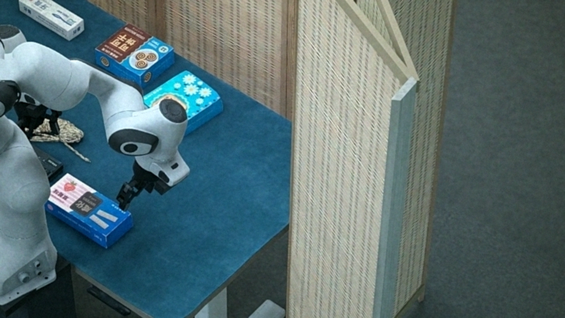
For the spot at pixel (359, 15) and the white toothpaste box located at (60, 21), which is farther from the camera?
white toothpaste box located at (60, 21)
From the spot at pixel (411, 88), how far is the beige rope hank located at (73, 136) (feet)? A rough figure will do. Number only.
5
I'm checking: the beige rope hank located at (73, 136) further than 10 ft from the camera? Yes or no?
yes
